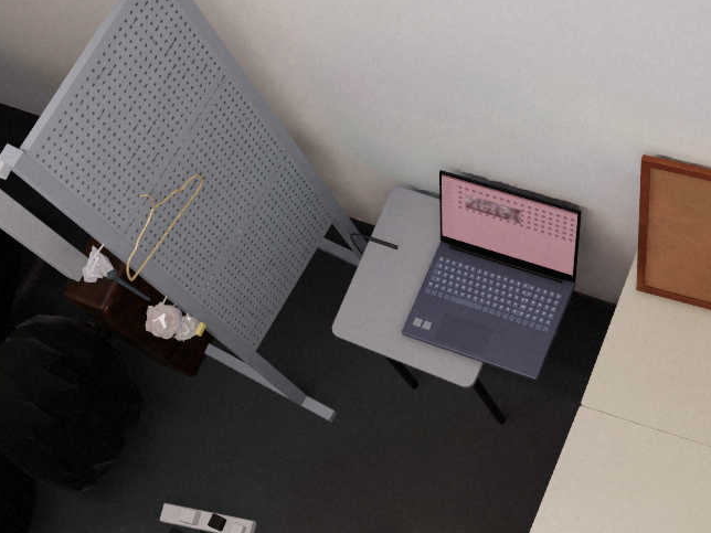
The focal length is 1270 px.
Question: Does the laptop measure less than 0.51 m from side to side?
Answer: yes

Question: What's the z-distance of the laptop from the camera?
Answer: Somewhere near 3.09 m.

